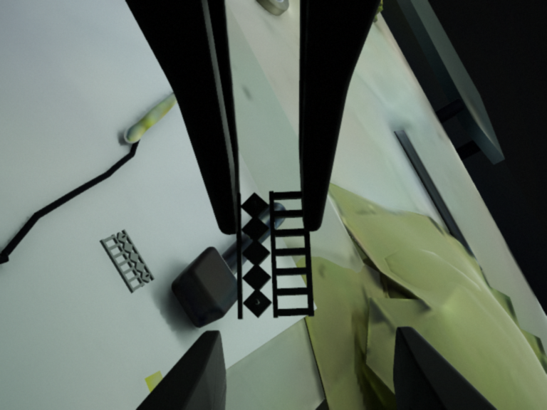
<question>How far away does the awl seen at 160,112 sit from the point where this was shot?</question>
<answer>It's about 318 millimetres away.</answer>
<question>Could you work out the distance between the small grey lattice plate seen at 124,248 and the small dark hammer seen at 214,280?</question>
<answer>Around 45 millimetres.</answer>
<question>Is point 197,280 more distant from the camera than 610 millimetres?</question>
<answer>No</answer>
<question>Which one is more in the foreground, the small grey lattice plate seen at 124,248 or the ruler seen at 412,154?</question>
<answer>The small grey lattice plate, by the look of it.</answer>
<question>what depth is point 33,185 at</question>
<answer>Point 33,185 sits about 235 millimetres away.</answer>
